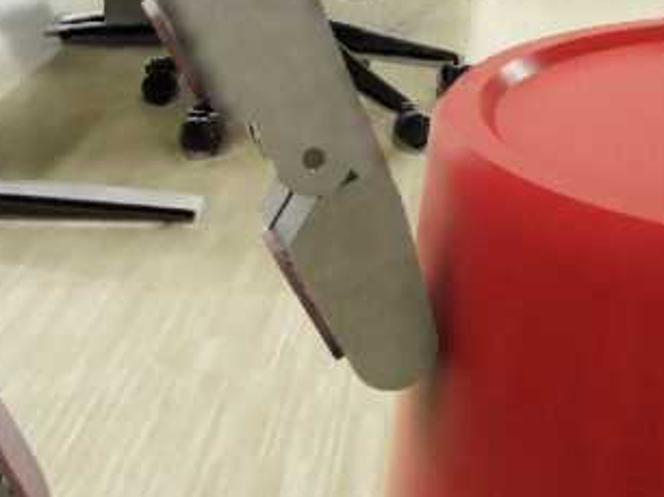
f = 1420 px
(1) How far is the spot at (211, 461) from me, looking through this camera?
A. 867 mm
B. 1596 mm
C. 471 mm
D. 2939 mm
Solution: B
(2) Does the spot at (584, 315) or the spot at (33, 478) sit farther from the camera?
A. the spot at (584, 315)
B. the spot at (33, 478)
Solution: B
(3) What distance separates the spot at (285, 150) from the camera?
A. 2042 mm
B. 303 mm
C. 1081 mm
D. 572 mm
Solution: B
